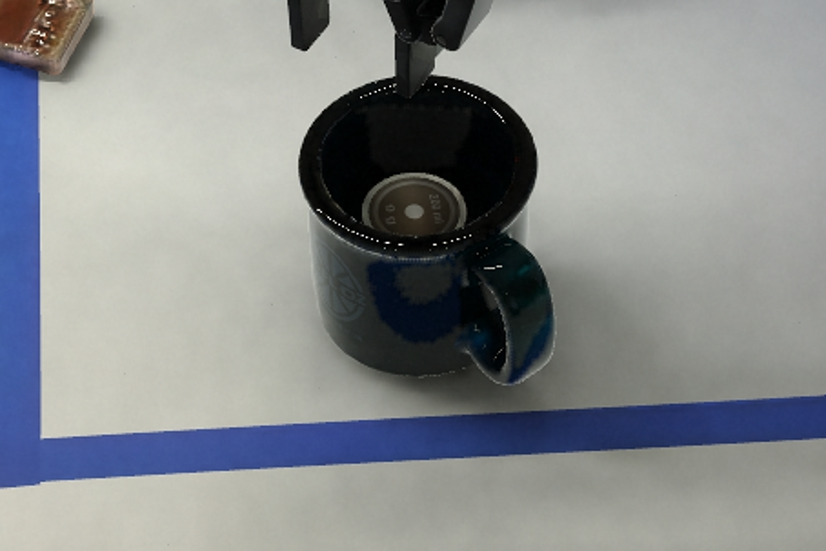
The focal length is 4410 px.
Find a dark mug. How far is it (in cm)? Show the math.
Position in the image: (379, 319)
Opposite edges: (309, 246), (529, 222)
Size in pixels = √((529 - 309)² + (246 - 222)²) = 221 px
Physical size ≈ 9.7 cm
Distance from the camera = focal length × physical size / size in pixels = 4410 × 9.7 / 221 = 193.6 cm
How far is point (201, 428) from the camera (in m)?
1.947
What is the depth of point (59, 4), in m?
2.098
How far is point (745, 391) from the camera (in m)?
1.948
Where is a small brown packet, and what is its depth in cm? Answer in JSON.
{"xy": [42, 31], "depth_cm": 208.8}
